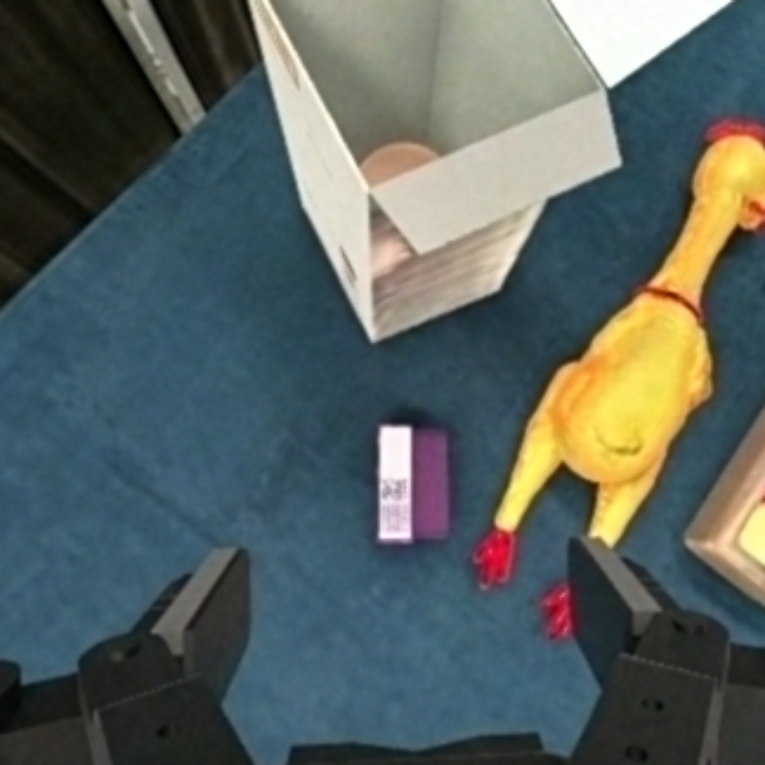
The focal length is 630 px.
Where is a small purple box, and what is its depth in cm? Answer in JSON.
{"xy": [421, 459], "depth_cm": 34.3}
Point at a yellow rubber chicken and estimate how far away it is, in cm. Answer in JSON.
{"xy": [619, 445], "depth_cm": 32.3}
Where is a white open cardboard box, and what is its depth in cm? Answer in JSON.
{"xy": [352, 31], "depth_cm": 27.8}
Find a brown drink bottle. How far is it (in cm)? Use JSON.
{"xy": [754, 520], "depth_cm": 33.0}
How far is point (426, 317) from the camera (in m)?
0.386
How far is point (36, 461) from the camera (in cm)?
35.7
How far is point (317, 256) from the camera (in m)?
0.399
